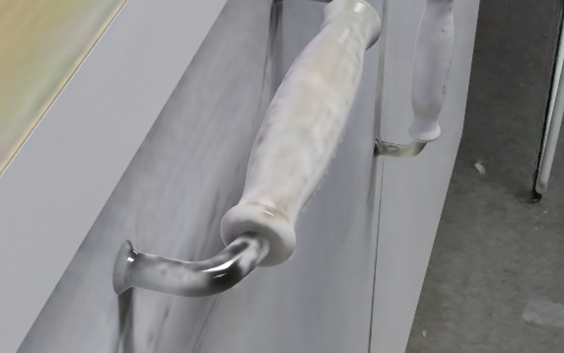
Please report the distance between the lens and the point at <346, 36>. Round it. Use a full sentence. The point at <346, 36> lies at roughly 12 in from the camera.
camera distance: the point at <363, 173> less than the point at <88, 60>? (yes/no) no
How far does the camera sit from the point at <319, 42>? Round it. Use a full sentence. In camera coordinates, the point at <319, 42> has a depth of 12 in.
For this image, is the point at <275, 156> less than 4 in away from the camera? (yes/no) no
So how far away from us is the point at <42, 84> in this picture? Round it. Use a full sentence. The camera is separated from the point at <42, 84> by 6 in.
i need the depth for the point at <266, 323>
Round it. Use a full sentence. The image puts the point at <266, 323> at a depth of 17 in.
How much is the distance from the point at <88, 60> to the point at <275, 156>? Round it. Use a full sentence. The point at <88, 60> and the point at <275, 156> sit about 4 in from each other.
